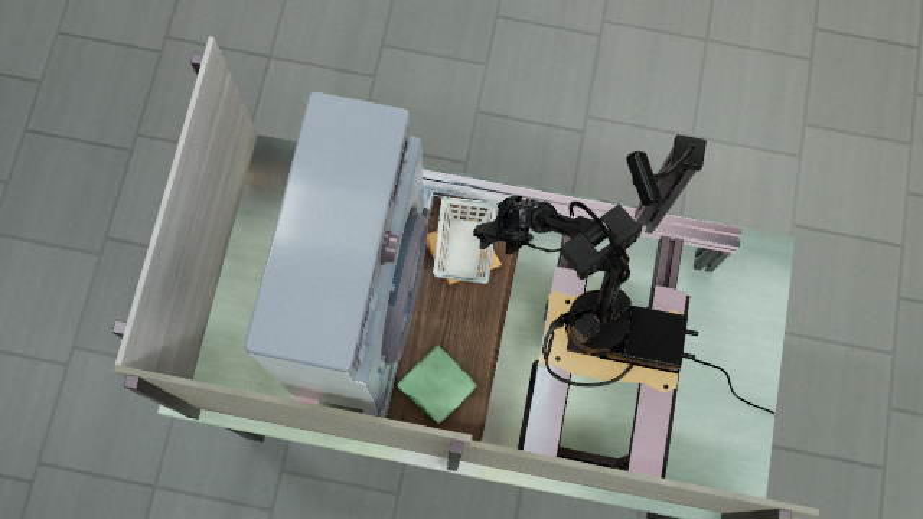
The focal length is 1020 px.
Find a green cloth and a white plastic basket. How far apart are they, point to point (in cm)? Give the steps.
Green cloth: at (427, 378), depth ≈ 180.1 cm
White plastic basket: at (460, 265), depth ≈ 185.1 cm
Difference in the image plane ≈ 20.7 cm
Depth difference = 185.1 - 180.1 = 5.0 cm
Total distance = sqrt(difference in the image plane^2 + depth difference^2) = sqrt(20.7^2 + 5.0^2) = 21.3 cm
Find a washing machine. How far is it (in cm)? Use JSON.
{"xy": [325, 260], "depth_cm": 136.5}
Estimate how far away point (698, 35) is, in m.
2.955
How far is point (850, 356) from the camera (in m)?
2.717
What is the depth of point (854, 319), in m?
2.744
